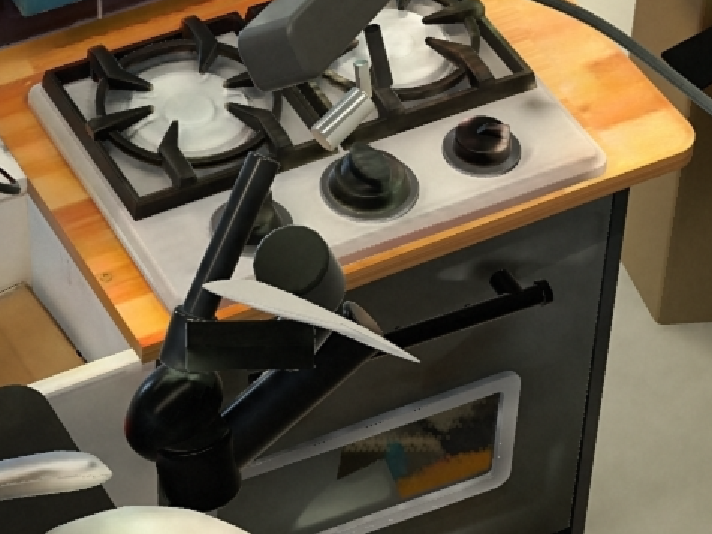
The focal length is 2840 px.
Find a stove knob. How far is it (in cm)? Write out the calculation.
Location: (380, 190)
Edges: (335, 164), (406, 200)
Span in pixels = √((406 - 335)² + (200 - 164)²) = 80 px
Physical span ≈ 4.8 cm
Distance = focal length × physical span / span in pixels = 2840 × 4.8 / 80 = 170.4 cm
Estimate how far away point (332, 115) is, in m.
1.30
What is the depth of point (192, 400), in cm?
127.7
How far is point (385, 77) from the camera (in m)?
1.33
